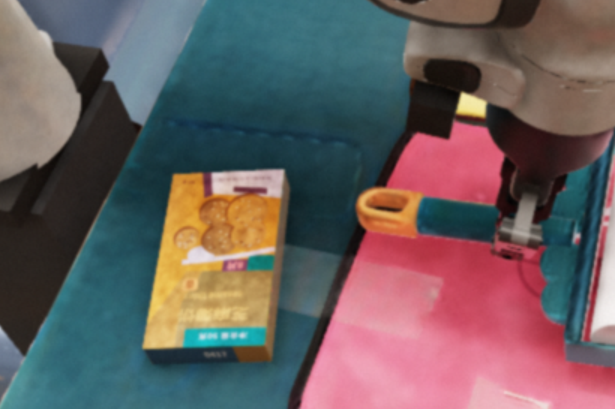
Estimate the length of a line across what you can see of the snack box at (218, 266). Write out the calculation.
Actual size: about 8.9 cm
Edges: (157, 261), (280, 273)
Size in pixels = sqrt((280 - 157)^2 + (273 - 261)^2) = 124 px
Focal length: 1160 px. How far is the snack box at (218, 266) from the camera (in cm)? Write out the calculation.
Depth = focal length * actual size / size in pixels = 1160 * 8.9 / 124 = 83.3 cm
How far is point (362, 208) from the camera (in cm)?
79.2
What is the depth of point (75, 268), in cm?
86.6
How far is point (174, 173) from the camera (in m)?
0.908
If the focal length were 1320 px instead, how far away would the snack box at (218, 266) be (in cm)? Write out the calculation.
Depth = focal length * actual size / size in pixels = 1320 * 8.9 / 124 = 94.7 cm
